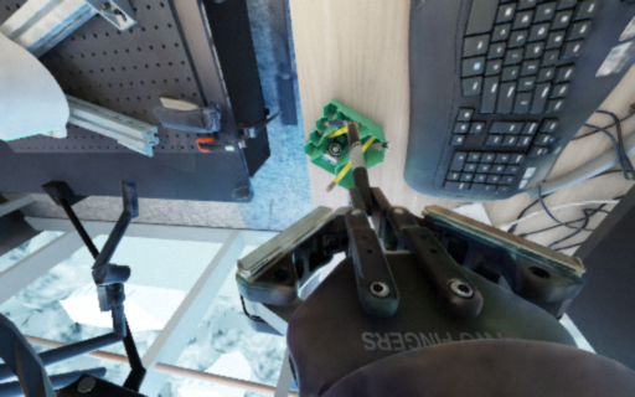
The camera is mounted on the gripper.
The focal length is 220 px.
### Find the distance between the spot at pixel x=57, y=195 and the camera. I need it in mm. Just the number.
627

### Find the distance between the spot at pixel x=457, y=47 and the camera. I need it in mm. Just the number.
297

### Find the distance between the spot at pixel x=587, y=304 and the camera. I need it in mm. Just the number.
345

### Find the distance between the spot at pixel x=82, y=70 and the camera. I need it in mm. Just the number.
422

